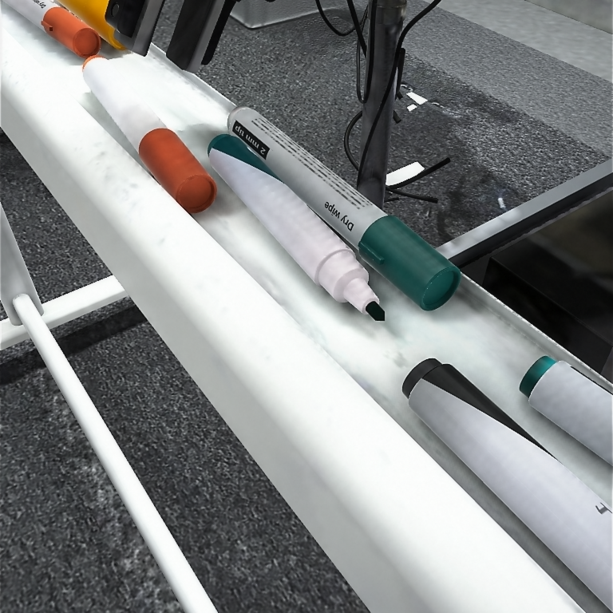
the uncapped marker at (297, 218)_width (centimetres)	1.7
